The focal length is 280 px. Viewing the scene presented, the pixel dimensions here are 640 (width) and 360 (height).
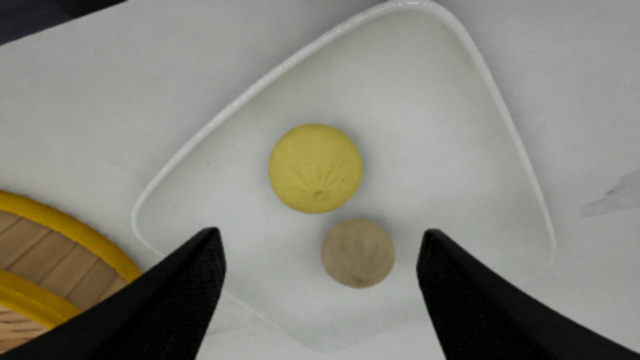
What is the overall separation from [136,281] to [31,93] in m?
0.167

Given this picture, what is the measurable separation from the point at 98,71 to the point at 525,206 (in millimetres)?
272

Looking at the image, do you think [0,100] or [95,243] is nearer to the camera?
[0,100]

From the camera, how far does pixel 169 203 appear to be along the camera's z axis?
18.3 cm

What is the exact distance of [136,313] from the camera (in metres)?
0.062

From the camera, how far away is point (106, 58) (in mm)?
152

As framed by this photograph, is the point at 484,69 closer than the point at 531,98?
Yes

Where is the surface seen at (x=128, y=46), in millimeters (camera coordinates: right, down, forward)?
(-102, -70, 149)

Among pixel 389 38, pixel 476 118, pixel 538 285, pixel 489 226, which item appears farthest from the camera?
pixel 538 285

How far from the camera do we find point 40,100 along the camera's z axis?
165 millimetres

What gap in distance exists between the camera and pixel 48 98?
0.164 meters

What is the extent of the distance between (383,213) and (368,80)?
9.5 centimetres

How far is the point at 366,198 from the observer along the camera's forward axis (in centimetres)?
19.4

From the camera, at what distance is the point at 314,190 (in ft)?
0.472

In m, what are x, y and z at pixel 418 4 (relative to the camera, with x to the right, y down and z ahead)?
(0.040, -0.071, 0.113)

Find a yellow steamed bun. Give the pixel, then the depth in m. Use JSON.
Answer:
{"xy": [319, 173], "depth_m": 0.142}

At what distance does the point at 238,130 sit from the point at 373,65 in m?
0.082

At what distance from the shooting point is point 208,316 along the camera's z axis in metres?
0.094
